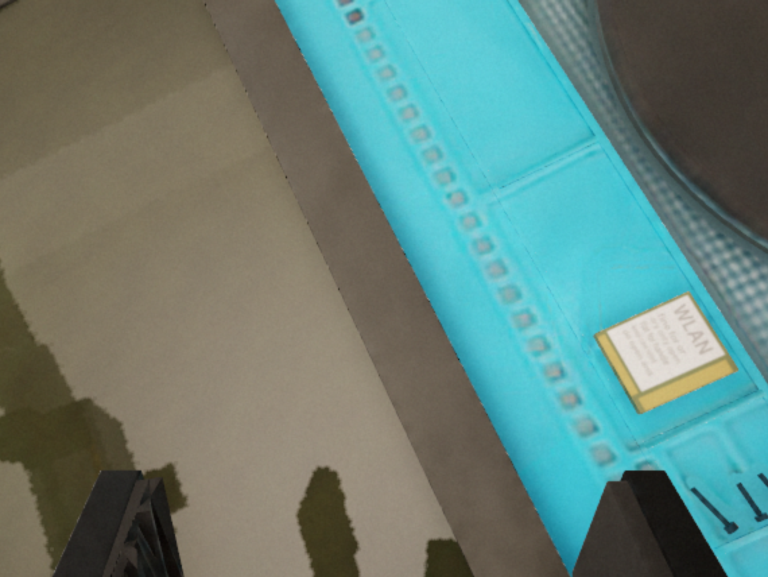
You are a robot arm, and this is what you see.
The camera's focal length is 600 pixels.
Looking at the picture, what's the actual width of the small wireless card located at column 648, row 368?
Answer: 3.0 centimeters
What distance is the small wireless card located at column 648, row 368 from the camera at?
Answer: 17.4 centimeters
